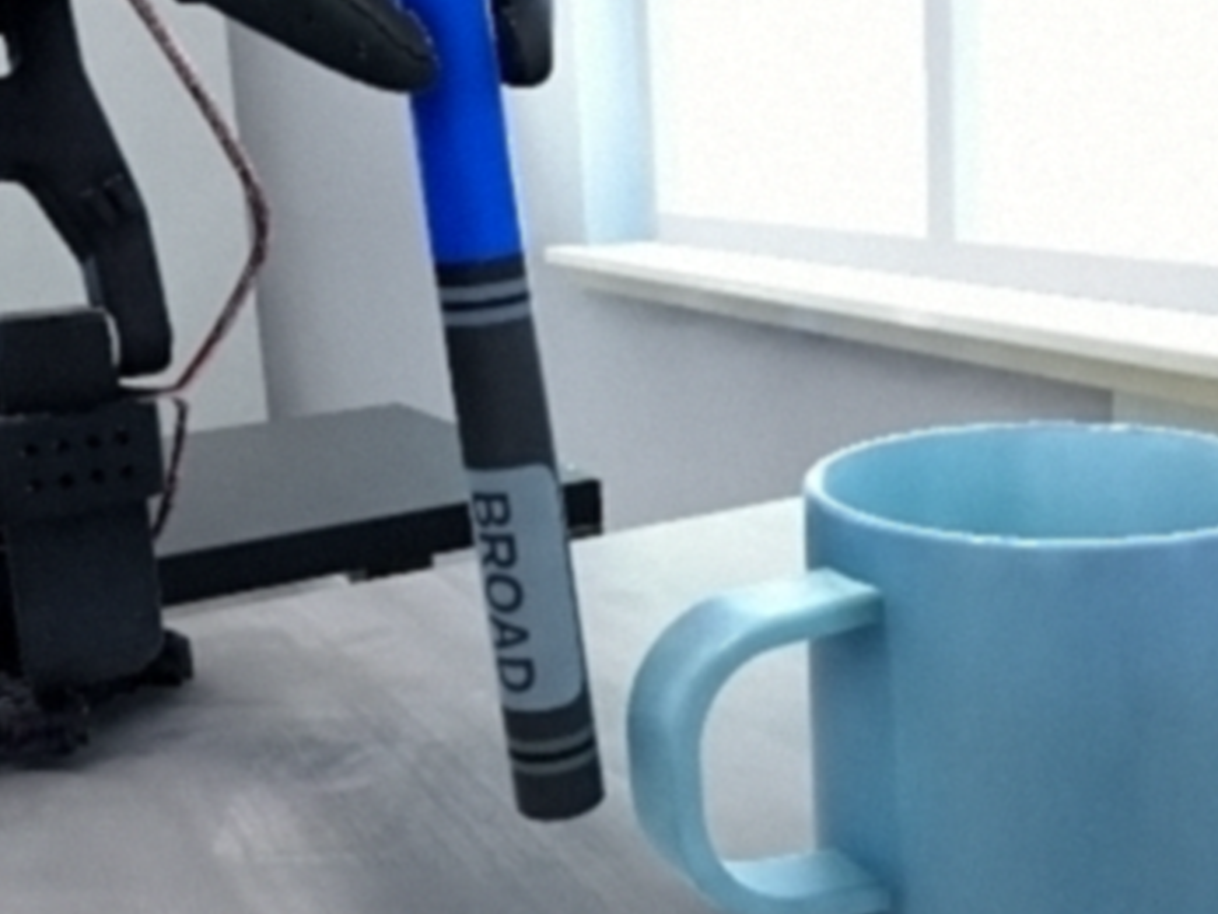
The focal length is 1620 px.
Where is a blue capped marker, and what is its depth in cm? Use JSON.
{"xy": [509, 502], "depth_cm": 24.8}
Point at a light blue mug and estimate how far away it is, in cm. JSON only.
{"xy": [1044, 901], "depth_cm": 27.4}
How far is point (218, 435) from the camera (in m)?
1.41
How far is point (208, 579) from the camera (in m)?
1.06
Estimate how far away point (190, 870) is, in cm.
40.8
